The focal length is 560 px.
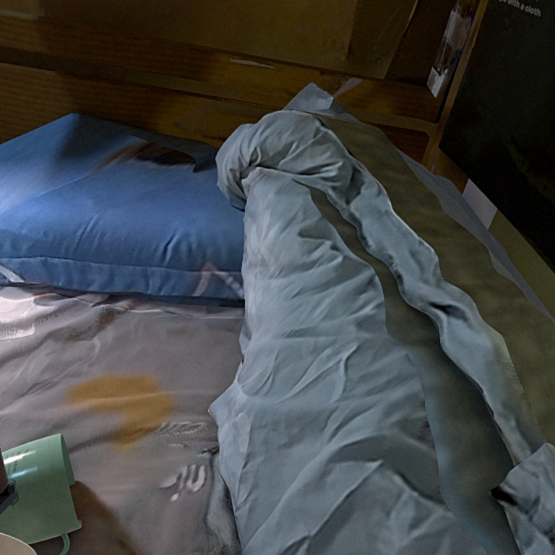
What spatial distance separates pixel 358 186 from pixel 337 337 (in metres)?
0.253

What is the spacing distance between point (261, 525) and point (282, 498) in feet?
0.113

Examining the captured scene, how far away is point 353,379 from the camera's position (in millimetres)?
553

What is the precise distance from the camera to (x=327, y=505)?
48.8 centimetres

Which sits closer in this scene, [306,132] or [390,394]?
[390,394]

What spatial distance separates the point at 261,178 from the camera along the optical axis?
32.44 inches

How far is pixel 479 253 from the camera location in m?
0.735

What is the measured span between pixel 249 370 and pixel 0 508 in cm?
31.8

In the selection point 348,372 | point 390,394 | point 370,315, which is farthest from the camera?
point 370,315

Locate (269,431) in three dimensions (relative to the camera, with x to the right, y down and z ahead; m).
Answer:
(-0.008, 0.155, 0.568)

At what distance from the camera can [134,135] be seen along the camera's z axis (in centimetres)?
110.3

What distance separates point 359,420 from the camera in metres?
0.509

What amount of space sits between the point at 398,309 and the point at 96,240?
0.465 m

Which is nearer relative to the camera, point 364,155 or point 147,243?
point 364,155

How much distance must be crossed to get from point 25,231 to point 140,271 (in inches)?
6.80

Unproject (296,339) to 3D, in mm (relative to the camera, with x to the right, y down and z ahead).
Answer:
(21, 67, 615)

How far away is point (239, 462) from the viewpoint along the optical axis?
1.911 ft

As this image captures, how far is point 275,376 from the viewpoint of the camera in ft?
2.006

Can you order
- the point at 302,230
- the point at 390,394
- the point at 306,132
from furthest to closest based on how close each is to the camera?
the point at 306,132
the point at 302,230
the point at 390,394

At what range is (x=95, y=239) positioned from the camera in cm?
83.4

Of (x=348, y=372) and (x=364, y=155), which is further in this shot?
(x=364, y=155)

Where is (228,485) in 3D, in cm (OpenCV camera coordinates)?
(-5.1, 21.7, 58.7)

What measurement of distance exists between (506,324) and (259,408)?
0.891 feet
